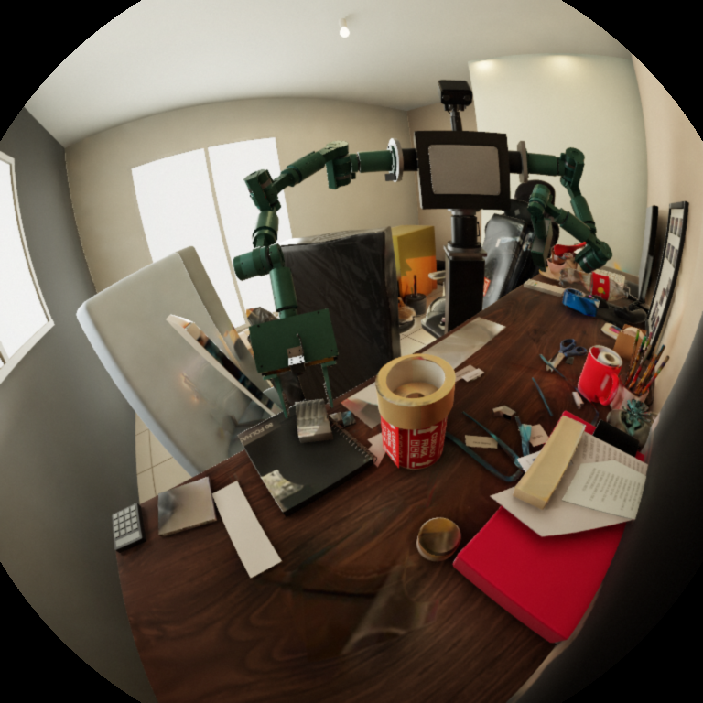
Could you figure out which of the long white slab at column 255, row 542 and the grey rectangular block at column 313, row 424 is farther away? The grey rectangular block.
Report the point-to-point distance between the angular panel at column 247, row 386 and the black spiral notebook at column 277, row 452. 14.0 cm.
What's the distance to the black spiral notebook at column 277, row 452 from the camera position? 45.4 cm.
Depth estimate for the silver-beige square slab at column 181, row 510, please. 36.0 cm.
How long would a straight line from the small yellowish cylinder at column 430, row 544 to the silver-beige square slab at column 181, row 510 be? 39.0 cm.
Estimate the camera's range to the angular panel at column 247, row 386. 50.9 cm.
Checking: how far is the point at column 344, row 583 from my camera right now? 27.0 cm.
